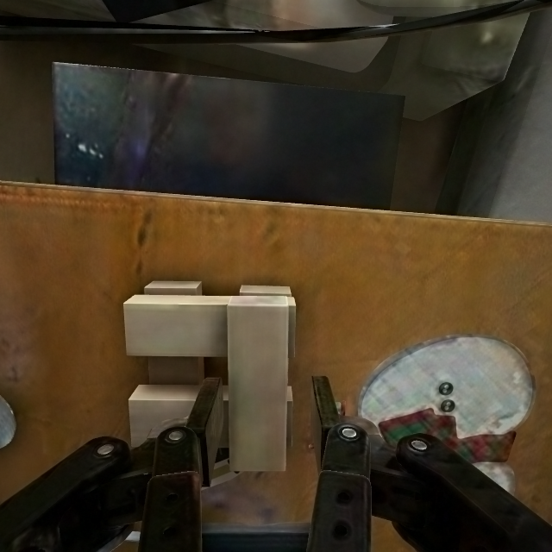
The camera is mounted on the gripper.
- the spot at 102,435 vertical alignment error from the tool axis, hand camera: 48 millimetres down.
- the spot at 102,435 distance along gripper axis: 45 millimetres.
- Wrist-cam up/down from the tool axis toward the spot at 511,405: Down.
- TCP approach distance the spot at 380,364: 47 millimetres.
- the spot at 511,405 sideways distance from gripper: 133 millimetres right.
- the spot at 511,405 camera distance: 215 millimetres.
